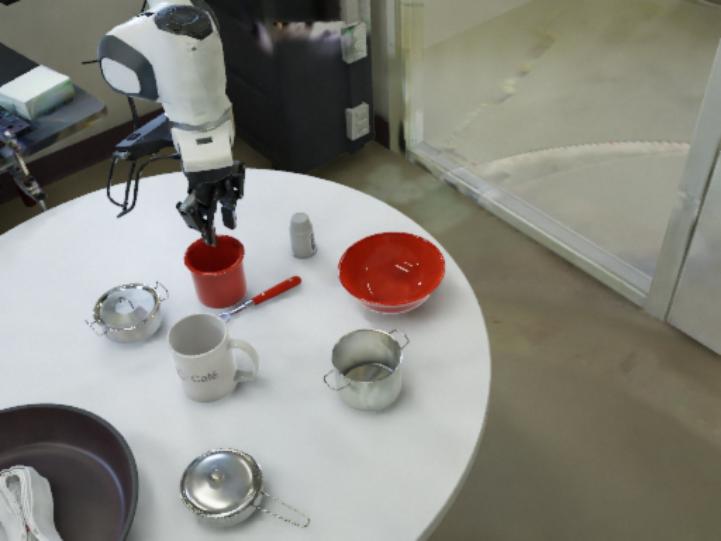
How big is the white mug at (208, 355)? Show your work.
Real size ≈ 12.3 cm
Edge pixels: (183, 317), (232, 391)
Size in the image = √((232 − 183)² + (391 − 317)²) = 89 px
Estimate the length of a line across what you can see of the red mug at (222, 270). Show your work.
Real size ≈ 7.9 cm
Edge pixels: (191, 278), (243, 265)
Size in the image = √((243 − 191)² + (278 − 265)²) = 54 px
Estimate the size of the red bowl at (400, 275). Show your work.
Real size ≈ 16.0 cm
Edge pixels: (337, 273), (444, 273)
Size in the image = 444 − 337 = 107 px
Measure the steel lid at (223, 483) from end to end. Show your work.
Real size ≈ 9.6 cm
Edge pixels: (180, 483), (258, 483)
Size in the image = 258 − 180 = 78 px
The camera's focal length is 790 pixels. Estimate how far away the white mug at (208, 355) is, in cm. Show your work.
Distance from the camera = focal length × real size / size in the image = 790 × 12.3 / 89 = 109.2 cm
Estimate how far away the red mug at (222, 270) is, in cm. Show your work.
Distance from the camera = focal length × real size / size in the image = 790 × 7.9 / 54 = 115.6 cm
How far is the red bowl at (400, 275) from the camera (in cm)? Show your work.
Distance from the camera = focal length × real size / size in the image = 790 × 16.0 / 107 = 118.1 cm
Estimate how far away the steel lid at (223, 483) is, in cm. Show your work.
Distance from the camera = focal length × real size / size in the image = 790 × 9.6 / 78 = 97.2 cm
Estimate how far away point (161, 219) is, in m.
1.399
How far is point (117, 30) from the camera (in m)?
1.028
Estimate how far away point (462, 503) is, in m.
1.780
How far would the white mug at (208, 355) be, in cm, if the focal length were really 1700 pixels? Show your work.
Distance from the camera = focal length × real size / size in the image = 1700 × 12.3 / 89 = 234.9 cm
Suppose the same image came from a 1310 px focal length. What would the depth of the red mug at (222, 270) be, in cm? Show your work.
Distance from the camera = focal length × real size / size in the image = 1310 × 7.9 / 54 = 191.6 cm
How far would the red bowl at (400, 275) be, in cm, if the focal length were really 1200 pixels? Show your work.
Distance from the camera = focal length × real size / size in the image = 1200 × 16.0 / 107 = 179.4 cm
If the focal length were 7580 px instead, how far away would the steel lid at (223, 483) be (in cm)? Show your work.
Distance from the camera = focal length × real size / size in the image = 7580 × 9.6 / 78 = 932.9 cm
